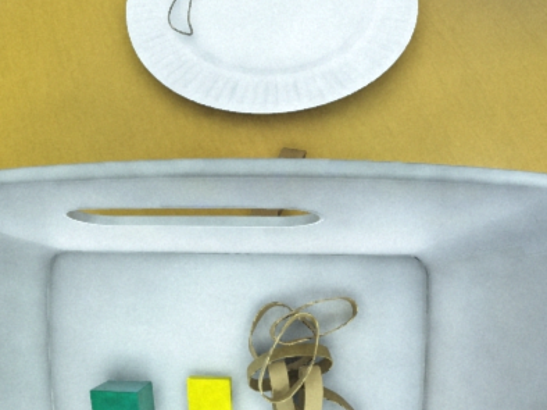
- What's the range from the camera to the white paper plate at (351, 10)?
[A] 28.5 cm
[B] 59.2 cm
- [A] 28.5 cm
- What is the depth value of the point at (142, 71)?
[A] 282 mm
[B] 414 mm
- [A] 282 mm
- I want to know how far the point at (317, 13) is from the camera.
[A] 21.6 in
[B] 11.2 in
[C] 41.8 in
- [B] 11.2 in
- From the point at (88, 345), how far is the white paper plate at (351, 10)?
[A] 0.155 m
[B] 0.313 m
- [B] 0.313 m
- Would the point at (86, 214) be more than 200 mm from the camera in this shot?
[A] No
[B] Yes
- [A] No
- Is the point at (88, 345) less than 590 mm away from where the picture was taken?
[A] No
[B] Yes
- [B] Yes
